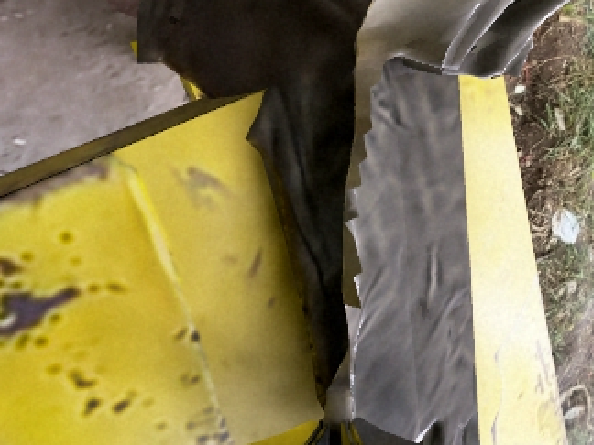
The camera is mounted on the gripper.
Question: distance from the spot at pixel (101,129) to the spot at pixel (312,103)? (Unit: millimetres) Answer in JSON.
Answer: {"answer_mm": 529}

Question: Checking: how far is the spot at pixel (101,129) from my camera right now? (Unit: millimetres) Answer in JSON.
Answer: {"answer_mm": 624}

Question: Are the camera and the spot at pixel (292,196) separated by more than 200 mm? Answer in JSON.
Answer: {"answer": false}

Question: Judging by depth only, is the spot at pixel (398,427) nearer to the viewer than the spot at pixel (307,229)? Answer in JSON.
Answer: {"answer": false}

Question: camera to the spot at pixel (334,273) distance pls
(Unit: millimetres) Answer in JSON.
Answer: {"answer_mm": 182}

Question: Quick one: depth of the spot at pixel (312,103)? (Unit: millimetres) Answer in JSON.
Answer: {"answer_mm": 158}

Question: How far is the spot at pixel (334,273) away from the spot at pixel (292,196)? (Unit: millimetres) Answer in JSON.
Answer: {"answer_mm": 35}

